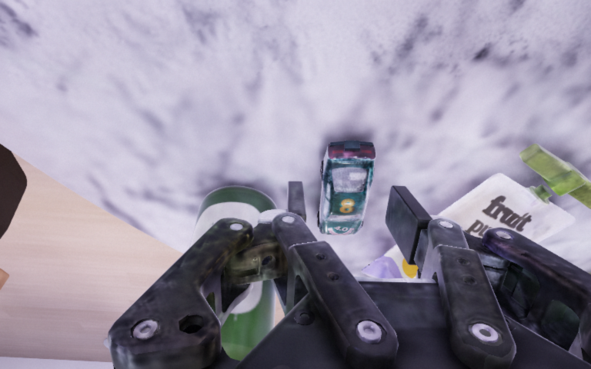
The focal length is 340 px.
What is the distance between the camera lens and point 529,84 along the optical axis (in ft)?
0.488

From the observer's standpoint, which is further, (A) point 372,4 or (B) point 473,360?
(A) point 372,4

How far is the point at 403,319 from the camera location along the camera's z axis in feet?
0.277

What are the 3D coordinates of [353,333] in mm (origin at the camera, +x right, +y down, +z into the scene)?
(12, 31, 72)

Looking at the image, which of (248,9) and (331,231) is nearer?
(248,9)

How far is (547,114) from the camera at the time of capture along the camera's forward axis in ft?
0.524

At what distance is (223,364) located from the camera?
7.7 centimetres

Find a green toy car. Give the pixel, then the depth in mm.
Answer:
(342, 167), 167 mm

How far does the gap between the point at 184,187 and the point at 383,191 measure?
0.116m

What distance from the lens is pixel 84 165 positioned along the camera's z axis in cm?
18.6

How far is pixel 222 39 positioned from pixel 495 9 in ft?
0.343

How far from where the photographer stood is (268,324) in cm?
15.1

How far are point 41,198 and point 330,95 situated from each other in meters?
1.554

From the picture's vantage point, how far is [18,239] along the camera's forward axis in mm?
1530

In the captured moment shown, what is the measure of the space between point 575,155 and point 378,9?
135 mm

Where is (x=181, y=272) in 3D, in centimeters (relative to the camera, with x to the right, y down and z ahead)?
(-3.1, 2.4, 9.3)

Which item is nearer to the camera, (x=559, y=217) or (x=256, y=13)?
(x=256, y=13)

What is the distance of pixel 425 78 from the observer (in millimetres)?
147
